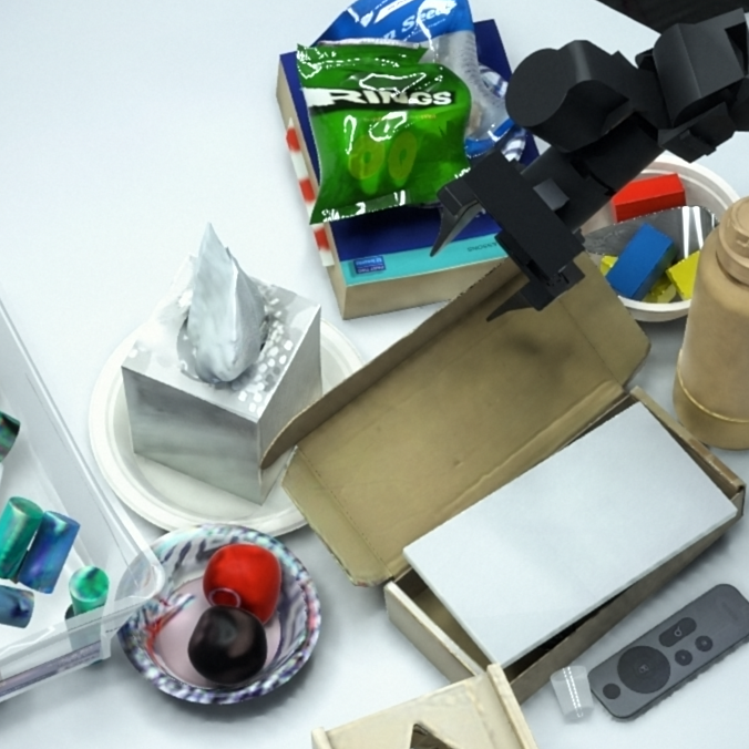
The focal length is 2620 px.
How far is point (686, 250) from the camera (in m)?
2.095
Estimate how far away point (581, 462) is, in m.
1.975
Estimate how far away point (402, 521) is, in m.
1.954
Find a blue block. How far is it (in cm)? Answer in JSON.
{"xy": [626, 270], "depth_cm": 206.6}
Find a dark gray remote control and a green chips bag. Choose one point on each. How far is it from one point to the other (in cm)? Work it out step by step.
Dark gray remote control: at (660, 656), depth: about 195.0 cm
Green chips bag: at (381, 161), depth: about 205.0 cm
Difference across the image: about 43.2 cm
Depth difference = 205.0 - 195.0 = 10.0 cm
Straight-line distance = sqrt(difference across the image^2 + depth difference^2) = sqrt(43.2^2 + 10.0^2) = 44.3 cm
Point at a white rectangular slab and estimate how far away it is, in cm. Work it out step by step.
Position in the image: (592, 531)
Opposite edges: (529, 470), (612, 597)
Apparent size = sqrt((612 - 529)^2 + (597 - 470)^2) = 152 px
True size: about 11.8 cm
Depth = focal length * true size / apparent size = 2620 * 11.8 / 152 = 203.4 cm
